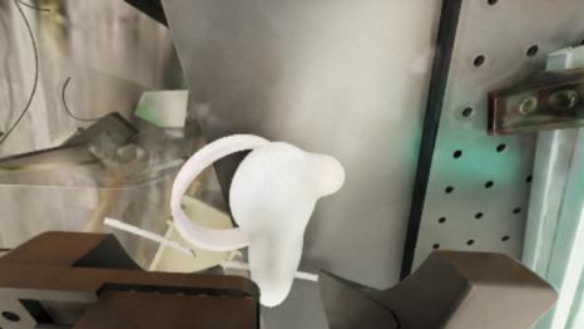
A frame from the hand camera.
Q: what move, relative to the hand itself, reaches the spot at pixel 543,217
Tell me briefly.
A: Estimate: 7 inches right, 2 inches up and 0 inches forward.
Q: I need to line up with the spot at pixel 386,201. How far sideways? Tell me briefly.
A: 4 inches right.
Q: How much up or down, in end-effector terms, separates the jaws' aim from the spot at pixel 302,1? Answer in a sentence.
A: That's 7 inches up, gripper frame.
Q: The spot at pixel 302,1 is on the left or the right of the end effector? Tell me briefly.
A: right
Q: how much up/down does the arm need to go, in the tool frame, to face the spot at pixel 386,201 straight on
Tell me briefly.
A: Estimate: 2 inches up.
